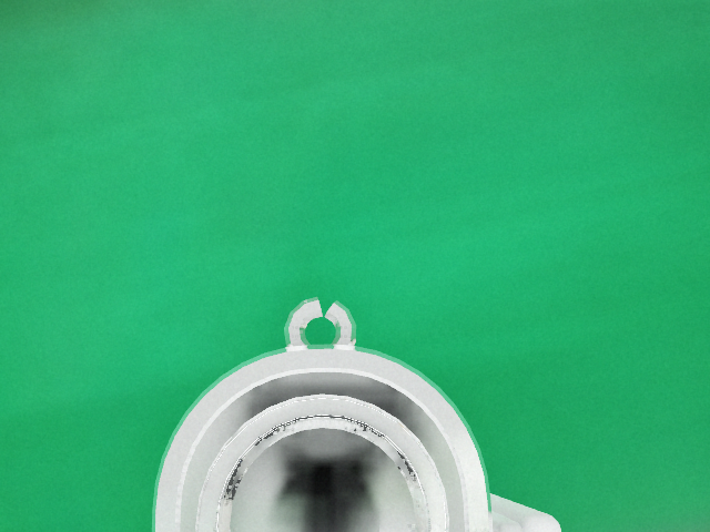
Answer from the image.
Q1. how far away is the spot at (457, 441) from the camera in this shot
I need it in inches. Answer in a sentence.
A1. The spot at (457, 441) is at a depth of 3.2 in.

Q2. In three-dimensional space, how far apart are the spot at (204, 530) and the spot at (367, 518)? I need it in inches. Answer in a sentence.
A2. The estimated distance from the spot at (367, 518) to the spot at (204, 530) is 0.7 in.

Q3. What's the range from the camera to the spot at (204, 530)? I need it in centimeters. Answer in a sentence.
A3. From the lens, the spot at (204, 530) is about 7.8 cm away.

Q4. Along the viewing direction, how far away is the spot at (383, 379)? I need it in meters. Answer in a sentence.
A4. The z-distance from the camera to the spot at (383, 379) is 0.083 m.

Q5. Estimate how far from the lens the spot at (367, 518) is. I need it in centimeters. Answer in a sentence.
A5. The camera is separated from the spot at (367, 518) by 7.9 cm.

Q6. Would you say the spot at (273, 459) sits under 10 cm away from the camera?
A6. yes

